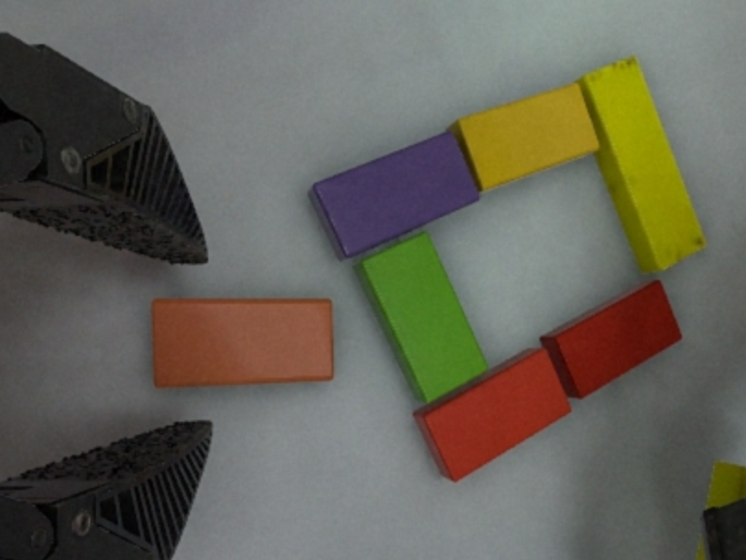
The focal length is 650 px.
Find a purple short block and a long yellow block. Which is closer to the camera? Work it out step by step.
Purple short block: at (419, 175), depth ~ 25.2 cm
Long yellow block: at (643, 190), depth ~ 28.9 cm
Comparison: 25.2 < 28.9
Closer: purple short block
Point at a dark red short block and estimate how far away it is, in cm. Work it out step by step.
Pixel: (621, 330)
Endpoints: (596, 306), (630, 370)
Apparent span = sqrt((630 - 596)**2 + (370 - 306)**2) = 72 px
Physical span ~ 3.2 cm
Distance = focal length * physical span / apparent span = 650 * 3.2 / 72 = 28.9 cm
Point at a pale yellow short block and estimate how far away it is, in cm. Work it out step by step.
Pixel: (553, 115)
Endpoints: (511, 103), (536, 173)
Apparent span = sqrt((536 - 511)**2 + (173 - 103)**2) = 74 px
Physical span ~ 3.0 cm
Distance = focal length * physical span / apparent span = 650 * 3.0 / 74 = 26.4 cm
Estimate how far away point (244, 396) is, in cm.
24.2
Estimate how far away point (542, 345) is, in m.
0.286
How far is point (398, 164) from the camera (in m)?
0.249
